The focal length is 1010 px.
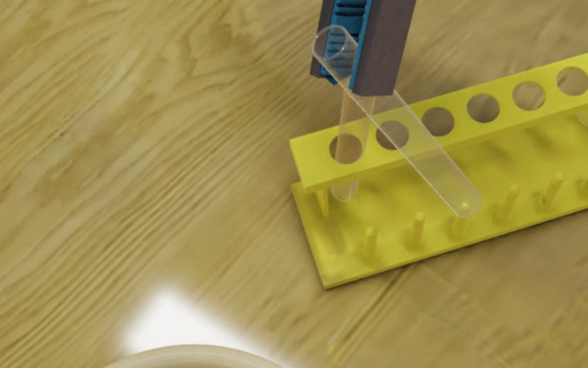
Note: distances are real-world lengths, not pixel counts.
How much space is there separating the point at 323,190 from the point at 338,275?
75 mm

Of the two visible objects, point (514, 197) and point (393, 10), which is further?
point (514, 197)

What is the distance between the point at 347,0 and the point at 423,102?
210 millimetres

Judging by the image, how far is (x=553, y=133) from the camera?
0.736m

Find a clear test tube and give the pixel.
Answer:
(421, 145)

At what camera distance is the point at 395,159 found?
2.135ft

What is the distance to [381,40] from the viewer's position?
1.483ft

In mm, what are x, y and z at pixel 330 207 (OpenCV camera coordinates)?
(26, 17, 724)

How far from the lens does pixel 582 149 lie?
2.398 feet

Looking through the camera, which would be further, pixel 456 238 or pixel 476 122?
pixel 456 238

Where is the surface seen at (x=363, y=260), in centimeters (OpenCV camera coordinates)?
(4.9, 5.4, 70.6)

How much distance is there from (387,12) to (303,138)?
0.220 meters

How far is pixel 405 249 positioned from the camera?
710 mm

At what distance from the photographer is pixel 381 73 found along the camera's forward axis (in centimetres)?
46.1

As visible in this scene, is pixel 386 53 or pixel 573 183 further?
pixel 573 183

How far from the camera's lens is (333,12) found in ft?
1.531

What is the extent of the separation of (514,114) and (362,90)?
0.231 metres

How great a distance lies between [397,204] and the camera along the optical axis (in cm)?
72.3
